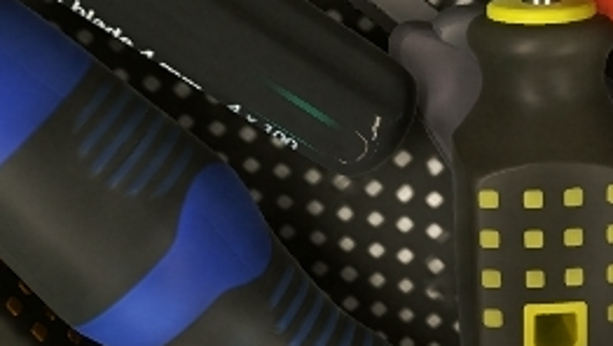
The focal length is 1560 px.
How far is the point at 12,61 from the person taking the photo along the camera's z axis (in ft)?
0.803

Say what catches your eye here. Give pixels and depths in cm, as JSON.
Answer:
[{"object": "large blue black screwdriver", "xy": [17, 125], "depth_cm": 24.3}]

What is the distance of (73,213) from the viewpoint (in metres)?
0.246

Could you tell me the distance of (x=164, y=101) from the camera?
27.7cm

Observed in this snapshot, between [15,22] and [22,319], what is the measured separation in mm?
52

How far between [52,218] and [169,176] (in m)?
0.019

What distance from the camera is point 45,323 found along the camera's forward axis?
0.273 meters

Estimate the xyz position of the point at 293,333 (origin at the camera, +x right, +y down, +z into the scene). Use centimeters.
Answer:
(-0.2, 2.7, 26.2)

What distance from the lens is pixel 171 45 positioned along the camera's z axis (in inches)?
9.90

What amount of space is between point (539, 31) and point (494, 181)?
2.4cm

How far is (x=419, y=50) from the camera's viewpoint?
0.852 feet

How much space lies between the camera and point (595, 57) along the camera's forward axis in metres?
0.236

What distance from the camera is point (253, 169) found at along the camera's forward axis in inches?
11.06

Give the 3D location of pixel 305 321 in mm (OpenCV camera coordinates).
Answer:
(0, 25, 263)

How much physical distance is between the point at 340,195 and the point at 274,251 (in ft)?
0.075
